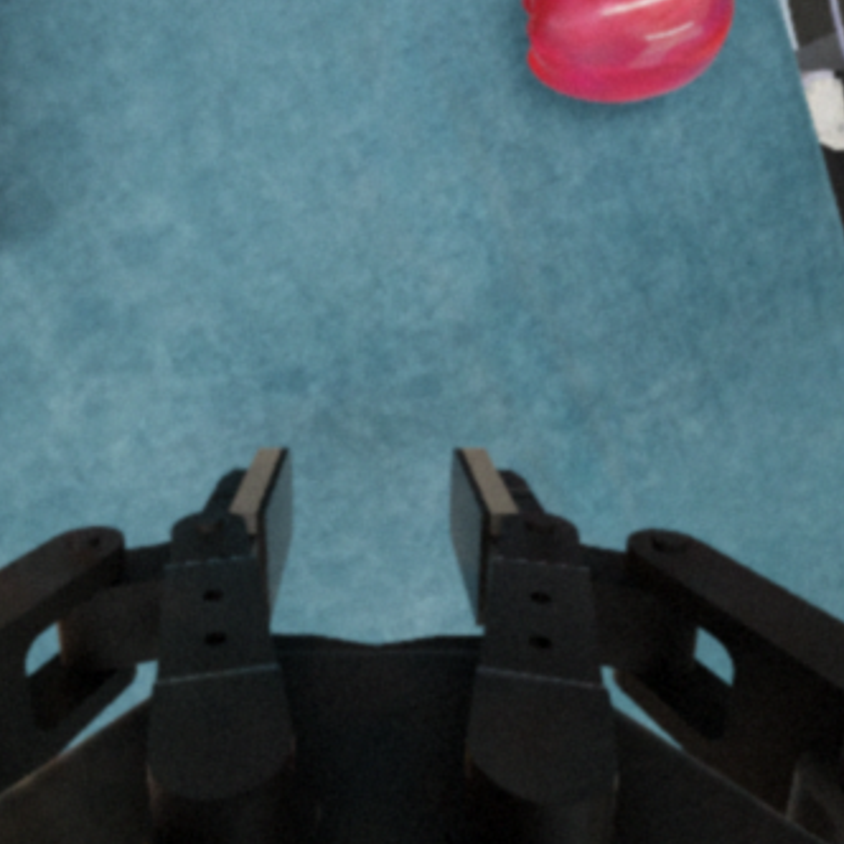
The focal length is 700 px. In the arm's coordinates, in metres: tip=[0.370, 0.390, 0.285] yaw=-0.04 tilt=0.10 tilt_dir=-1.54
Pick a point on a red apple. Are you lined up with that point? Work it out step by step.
Red apple: pixel (611, 24)
Spot straight below the gripper: (365, 269)
Gap right in the picture ≈ 0.101 m
Gap up in the picture ≈ 0.114 m
Picture right, in the arm's axes = (cos(yaw), sin(yaw)) = (cos(-0.04), sin(-0.04)) = (0.999, -0.040)
Picture up, in the arm's axes = (-sin(yaw), cos(yaw)) = (0.040, 0.999)
Move = gap right × picture right + gap up × picture up = 0.101 × (0.999, -0.040) + 0.114 × (0.040, 0.999) = (0.105, 0.110) m
Target = tip + move = (0.370, 0.390) + (0.105, 0.110) = (0.475, 0.500) m
Length of the move = √(0.105² + 0.110²) = 0.152 m
Lined up (within 0.02 m)? 0.152 ≥ 0.02, so no
